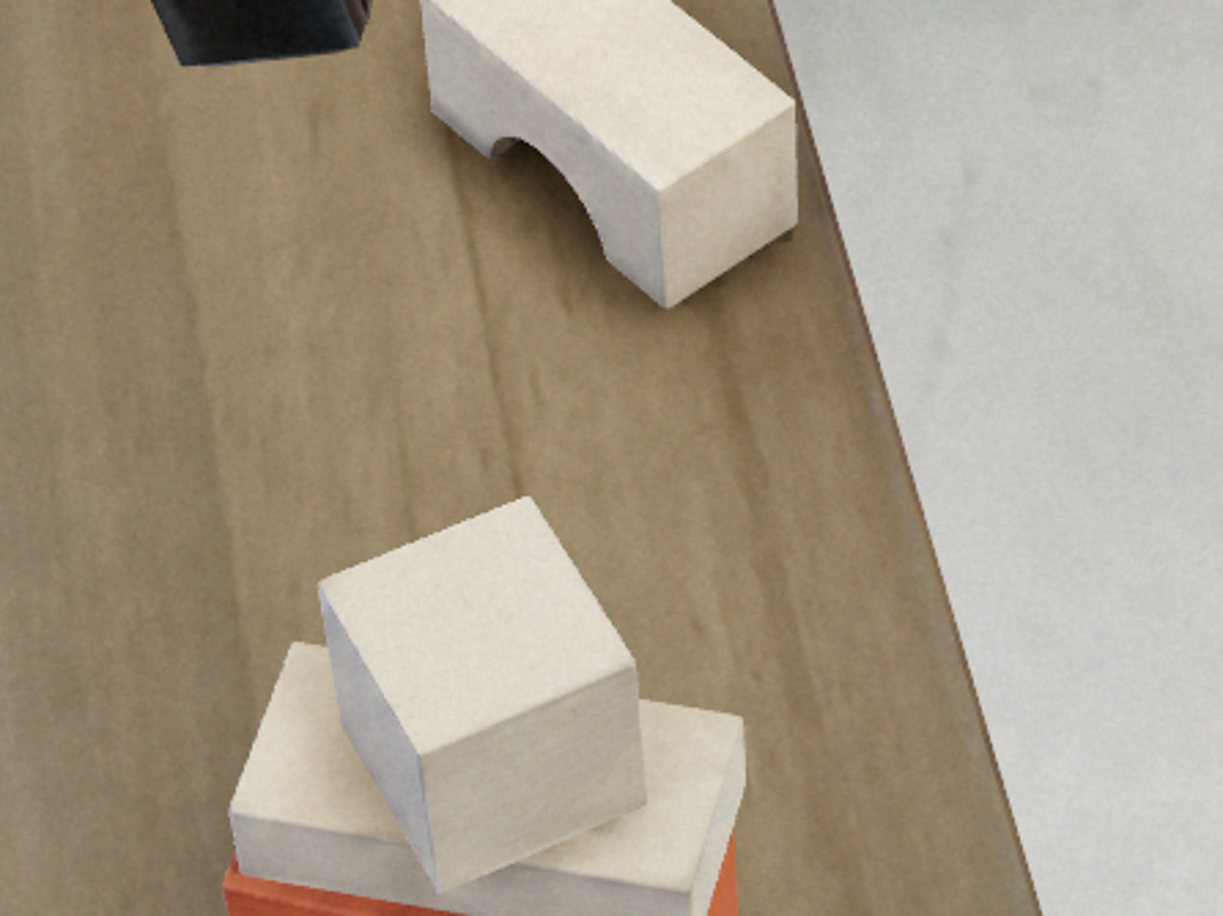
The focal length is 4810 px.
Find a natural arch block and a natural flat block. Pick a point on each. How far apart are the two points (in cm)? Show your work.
Natural arch block: pixel (494, 42), depth: about 77.4 cm
Natural flat block: pixel (308, 813), depth: about 60.3 cm
Offset in the image plane: about 11.3 cm
Depth offset = 77.4 - 60.3 = 17.1 cm
Total distance = sqrt(offset in the image plane^2 + depth offset^2) = sqrt(11.3^2 + 17.1^2) = 20.5 cm
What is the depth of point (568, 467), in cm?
75.6
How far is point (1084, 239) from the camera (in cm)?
174.0
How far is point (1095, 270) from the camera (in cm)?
173.0
